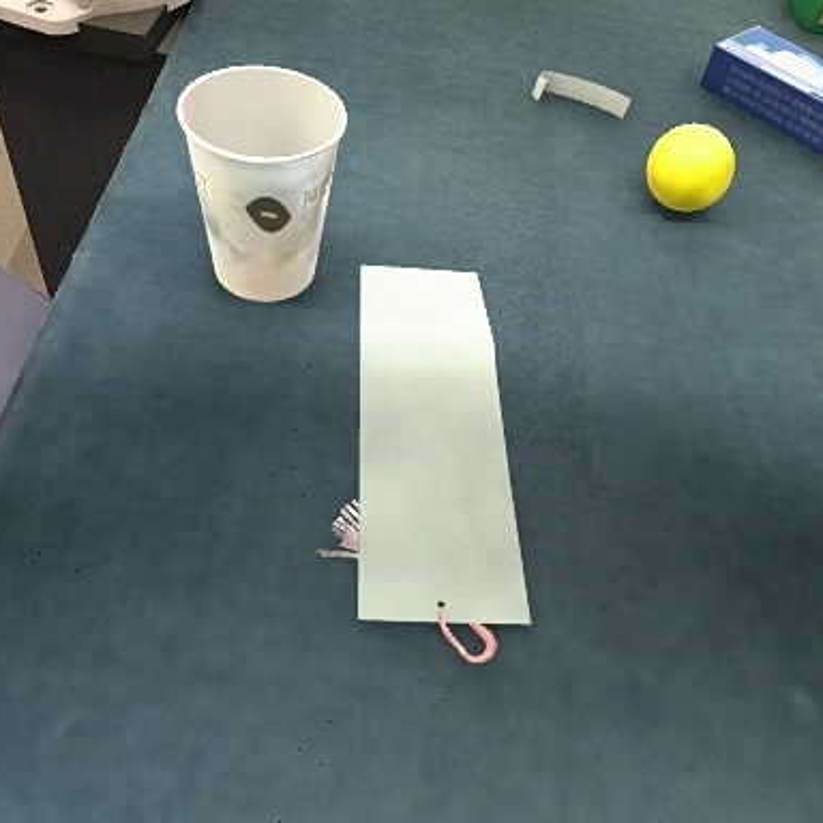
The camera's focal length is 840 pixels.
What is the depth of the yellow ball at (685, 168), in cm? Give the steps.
Physical size ≈ 4.9 cm
Edge pixels: (647, 168), (734, 168)
Size in the image = 734 - 647 = 87 px
Distance = focal length × physical size / size in the image = 840 × 4.9 / 87 = 47.3 cm
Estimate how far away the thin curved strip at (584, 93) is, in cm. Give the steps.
Physical size ≈ 6.6 cm
Edge pixels: (536, 84), (630, 103)
Size in the image = √((630 - 536)² + (103 - 84)²) = 96 px
Distance = focal length × physical size / size in the image = 840 × 6.6 / 96 = 57.8 cm
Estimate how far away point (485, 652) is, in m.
0.33
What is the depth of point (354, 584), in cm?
34.1
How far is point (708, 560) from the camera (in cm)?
36.8
